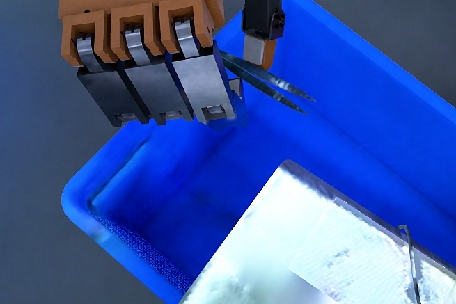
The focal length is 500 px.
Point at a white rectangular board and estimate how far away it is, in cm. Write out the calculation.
Pixel: (354, 248)
Endpoints: (312, 232), (416, 303)
Apparent size = sqrt((416 - 312)**2 + (303 - 232)**2) = 126 px
True size ~ 11.9 cm
Depth = focal length * true size / apparent size = 500 * 11.9 / 126 = 47.2 cm
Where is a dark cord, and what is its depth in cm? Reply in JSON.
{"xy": [418, 300], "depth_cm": 47.2}
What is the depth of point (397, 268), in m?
0.482
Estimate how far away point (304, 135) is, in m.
0.841
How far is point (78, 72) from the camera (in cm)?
37.6
